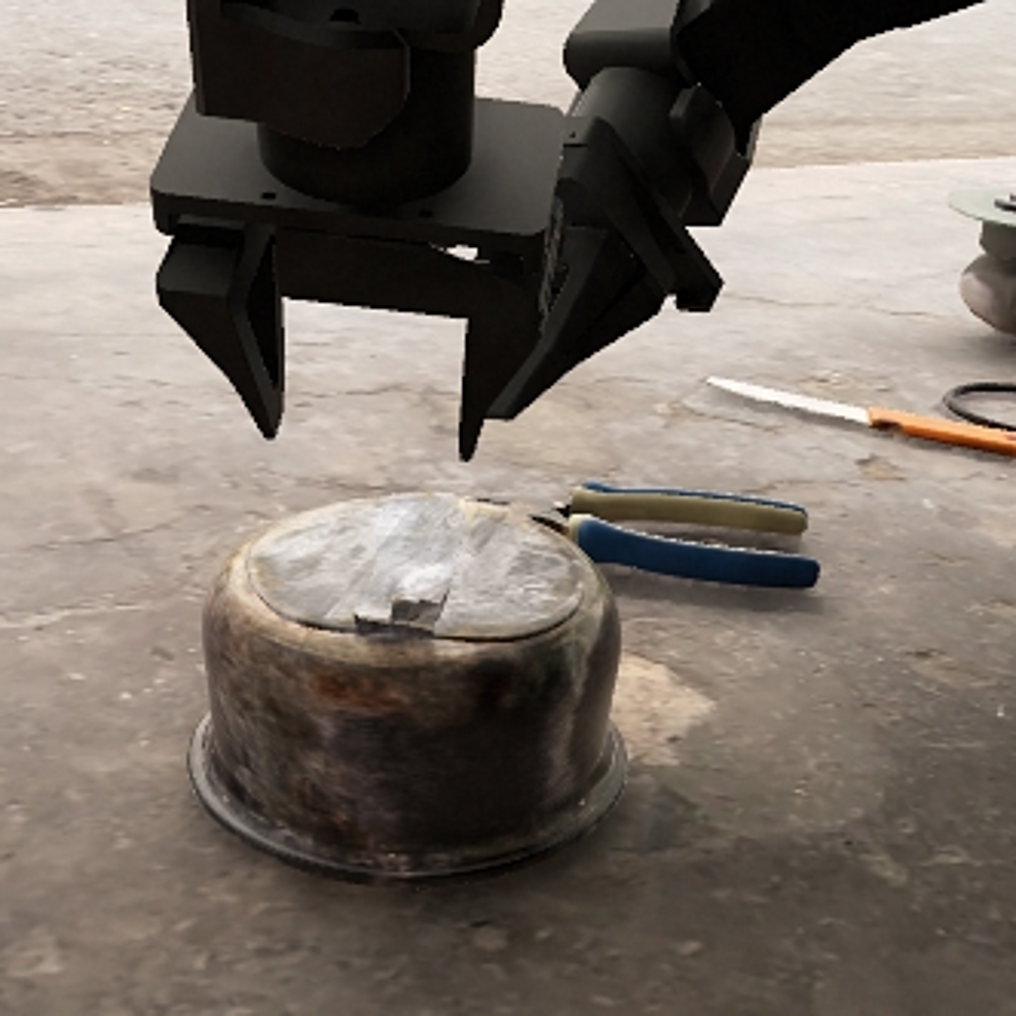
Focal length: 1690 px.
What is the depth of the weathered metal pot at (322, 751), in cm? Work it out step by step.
Actual span ~ 14.3 cm
Opposite edges: (208, 691), (615, 691)
Span in pixels = 615 - 208 = 407 px
Depth = focal length * actual span / span in pixels = 1690 * 14.3 / 407 = 59.4 cm
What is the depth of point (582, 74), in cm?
68.1
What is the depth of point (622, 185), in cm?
63.0
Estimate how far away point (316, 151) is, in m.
0.422
